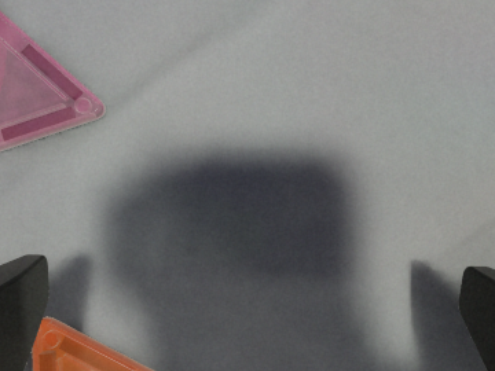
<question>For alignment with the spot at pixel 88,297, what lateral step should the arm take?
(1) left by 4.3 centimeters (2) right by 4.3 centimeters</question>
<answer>(1)</answer>
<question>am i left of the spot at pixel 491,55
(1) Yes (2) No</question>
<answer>(1)</answer>
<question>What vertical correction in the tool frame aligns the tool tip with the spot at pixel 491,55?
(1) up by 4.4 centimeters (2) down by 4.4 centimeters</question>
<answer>(1)</answer>
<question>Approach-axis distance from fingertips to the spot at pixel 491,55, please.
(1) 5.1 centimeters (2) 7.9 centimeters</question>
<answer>(1)</answer>
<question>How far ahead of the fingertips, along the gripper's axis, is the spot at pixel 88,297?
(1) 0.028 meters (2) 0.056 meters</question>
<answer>(1)</answer>
